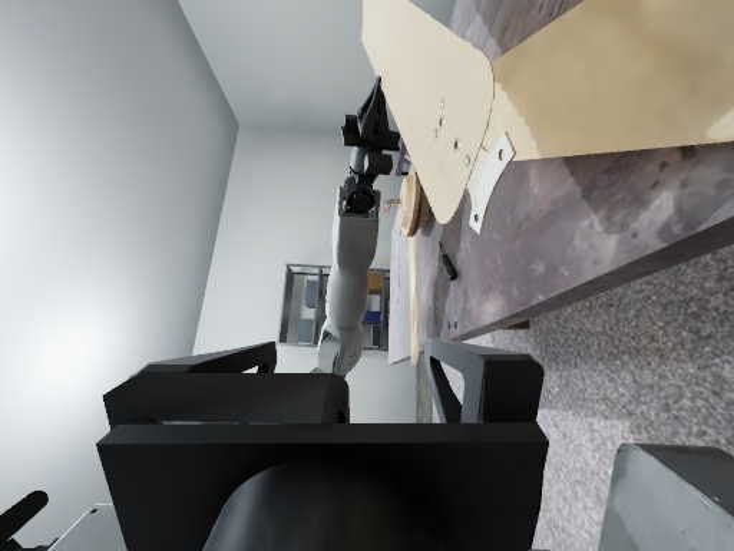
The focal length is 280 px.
| sensor-to-beige fan blade seen at 447,93 distance | 0.240 m. |
| the point at 491,464 → the beige fan blade seen at 447,93 length | 0.265 m. |
| depth of the point at 435,345 | 0.146 m. |
| depth at the point at 581,23 | 0.238 m. |
| Euclidean distance the point at 584,131 to the point at 370,201 | 0.409 m. |
| line length the point at 581,23 to the point at 320,422 | 0.354 m. |
| the point at 320,422 distance from lens | 0.070 m. |
